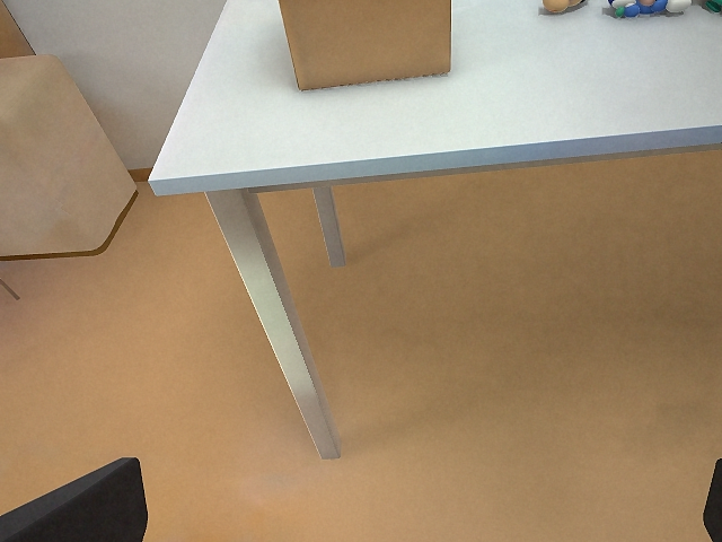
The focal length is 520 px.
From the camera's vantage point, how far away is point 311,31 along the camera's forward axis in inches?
19.14

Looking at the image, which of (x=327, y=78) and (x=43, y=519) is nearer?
(x=43, y=519)

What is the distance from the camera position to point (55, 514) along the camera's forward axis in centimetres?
6.5

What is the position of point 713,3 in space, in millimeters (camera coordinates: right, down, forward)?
(370, -280, 542)

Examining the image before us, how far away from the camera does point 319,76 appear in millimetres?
519

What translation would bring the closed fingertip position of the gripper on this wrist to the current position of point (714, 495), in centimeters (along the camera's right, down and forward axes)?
(4.9, 0.1, -0.1)

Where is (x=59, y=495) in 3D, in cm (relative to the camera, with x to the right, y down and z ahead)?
(-4.1, 3.0, 7.0)

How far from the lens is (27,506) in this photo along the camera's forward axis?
0.066m

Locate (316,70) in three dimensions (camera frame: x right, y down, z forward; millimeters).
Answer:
(-44, -200, 515)

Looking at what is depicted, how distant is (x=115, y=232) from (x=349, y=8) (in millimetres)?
1284

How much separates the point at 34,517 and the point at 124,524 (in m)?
0.023

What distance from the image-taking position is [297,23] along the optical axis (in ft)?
1.577

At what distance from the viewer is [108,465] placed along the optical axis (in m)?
0.082

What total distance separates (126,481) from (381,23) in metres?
0.482

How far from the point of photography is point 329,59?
1.662ft

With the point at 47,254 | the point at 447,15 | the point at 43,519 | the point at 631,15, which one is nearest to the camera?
the point at 43,519

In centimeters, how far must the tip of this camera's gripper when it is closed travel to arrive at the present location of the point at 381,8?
47.2

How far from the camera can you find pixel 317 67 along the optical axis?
0.512 meters

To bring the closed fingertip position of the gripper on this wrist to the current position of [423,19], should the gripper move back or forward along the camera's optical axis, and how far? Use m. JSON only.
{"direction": "forward", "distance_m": 0.390}

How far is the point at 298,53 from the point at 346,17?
0.192ft

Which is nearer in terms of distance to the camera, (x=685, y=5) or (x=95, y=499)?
(x=95, y=499)

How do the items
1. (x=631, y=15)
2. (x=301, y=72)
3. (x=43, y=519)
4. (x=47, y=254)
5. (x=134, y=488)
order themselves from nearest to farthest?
(x=43, y=519) < (x=134, y=488) < (x=301, y=72) < (x=631, y=15) < (x=47, y=254)

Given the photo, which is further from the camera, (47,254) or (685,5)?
(47,254)

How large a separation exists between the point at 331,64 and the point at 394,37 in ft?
0.219

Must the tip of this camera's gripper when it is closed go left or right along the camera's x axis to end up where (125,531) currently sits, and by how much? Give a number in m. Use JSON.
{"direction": "left", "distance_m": 0.049}

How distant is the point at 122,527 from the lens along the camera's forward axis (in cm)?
8.2

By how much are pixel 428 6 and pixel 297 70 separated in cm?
13.9
